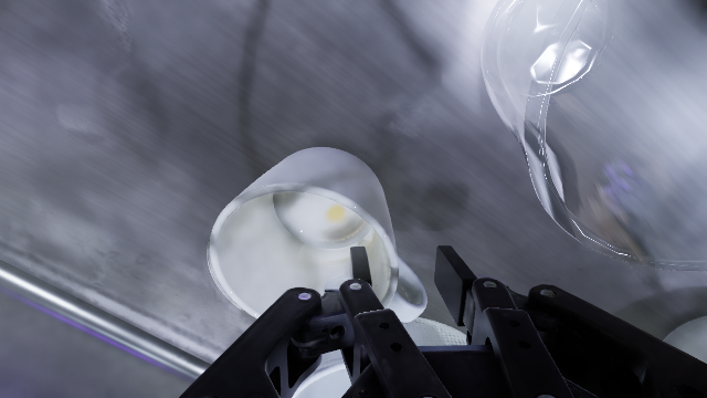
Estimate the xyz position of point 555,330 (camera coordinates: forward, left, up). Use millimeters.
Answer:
(117, -71, -46)

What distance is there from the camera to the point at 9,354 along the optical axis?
21.9cm

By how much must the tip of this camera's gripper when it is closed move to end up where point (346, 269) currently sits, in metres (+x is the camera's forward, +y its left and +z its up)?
(0.037, 0.028, -0.010)

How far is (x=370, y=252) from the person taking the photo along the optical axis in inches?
7.89

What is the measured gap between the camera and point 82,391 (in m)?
0.227

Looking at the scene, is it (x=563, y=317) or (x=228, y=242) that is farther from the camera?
(x=228, y=242)

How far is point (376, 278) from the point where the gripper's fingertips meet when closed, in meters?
0.017

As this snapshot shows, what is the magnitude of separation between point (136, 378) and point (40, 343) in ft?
0.222

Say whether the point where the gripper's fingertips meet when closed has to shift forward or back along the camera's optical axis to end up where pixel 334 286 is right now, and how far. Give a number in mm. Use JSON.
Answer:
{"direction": "back", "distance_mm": 38}

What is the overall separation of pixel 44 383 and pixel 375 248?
0.237m

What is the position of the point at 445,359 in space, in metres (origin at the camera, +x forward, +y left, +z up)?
(0.090, -0.025, -0.043)

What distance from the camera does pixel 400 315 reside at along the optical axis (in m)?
0.171

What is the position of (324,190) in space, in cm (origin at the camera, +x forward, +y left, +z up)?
(13.4, 1.2, 0.3)

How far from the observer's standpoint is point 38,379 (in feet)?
0.716

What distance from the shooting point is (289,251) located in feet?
0.701

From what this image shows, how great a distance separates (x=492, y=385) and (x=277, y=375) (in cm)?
5.8

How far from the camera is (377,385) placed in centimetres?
8.1

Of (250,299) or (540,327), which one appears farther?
(250,299)

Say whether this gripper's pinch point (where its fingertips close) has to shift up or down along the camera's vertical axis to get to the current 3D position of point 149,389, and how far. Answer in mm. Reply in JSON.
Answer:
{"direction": "down", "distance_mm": 110}

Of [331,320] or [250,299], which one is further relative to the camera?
[250,299]

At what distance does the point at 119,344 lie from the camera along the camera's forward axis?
25.8 cm

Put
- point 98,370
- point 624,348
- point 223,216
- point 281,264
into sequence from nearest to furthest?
point 624,348 < point 223,216 < point 281,264 < point 98,370

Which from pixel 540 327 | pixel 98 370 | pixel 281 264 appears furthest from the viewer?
pixel 98 370

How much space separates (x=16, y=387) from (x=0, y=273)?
0.278 ft

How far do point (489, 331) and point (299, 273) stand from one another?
132mm

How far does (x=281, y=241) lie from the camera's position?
213 mm

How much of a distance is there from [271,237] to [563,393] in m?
0.168
